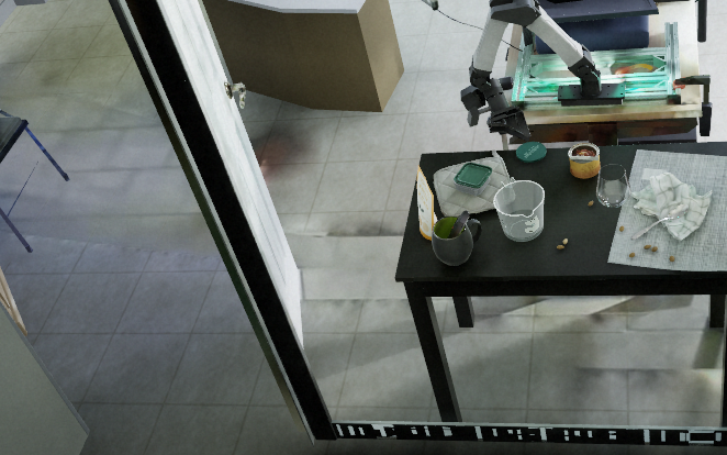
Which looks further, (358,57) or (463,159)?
(358,57)

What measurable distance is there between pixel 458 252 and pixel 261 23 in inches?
83.76

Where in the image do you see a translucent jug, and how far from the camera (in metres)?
[527,221], 2.515 metres

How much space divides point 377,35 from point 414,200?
162.8cm

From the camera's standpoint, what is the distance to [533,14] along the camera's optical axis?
268.4 centimetres

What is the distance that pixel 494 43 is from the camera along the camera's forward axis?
2780mm

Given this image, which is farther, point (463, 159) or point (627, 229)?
point (463, 159)

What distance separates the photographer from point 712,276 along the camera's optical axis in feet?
7.804

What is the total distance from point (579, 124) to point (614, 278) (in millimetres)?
686

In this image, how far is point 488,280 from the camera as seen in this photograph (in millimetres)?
2541

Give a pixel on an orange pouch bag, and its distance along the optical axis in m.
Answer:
(425, 197), 2.598 m

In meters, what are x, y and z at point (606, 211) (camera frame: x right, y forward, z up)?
(0.651, 2.602, 0.042)

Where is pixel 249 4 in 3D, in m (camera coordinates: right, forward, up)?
(-0.489, 4.252, 0.958)

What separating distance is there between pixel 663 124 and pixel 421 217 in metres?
0.837

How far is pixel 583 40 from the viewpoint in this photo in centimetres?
307.5

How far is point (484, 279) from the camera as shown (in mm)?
2540

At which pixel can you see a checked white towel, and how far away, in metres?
(661,188), 2.542 metres

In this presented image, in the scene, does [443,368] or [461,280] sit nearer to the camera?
[461,280]

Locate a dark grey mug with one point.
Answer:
[456,248]

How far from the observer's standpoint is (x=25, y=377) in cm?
309.8

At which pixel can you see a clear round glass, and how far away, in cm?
[606, 190], 254.6 cm

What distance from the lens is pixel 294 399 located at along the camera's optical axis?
3030 mm
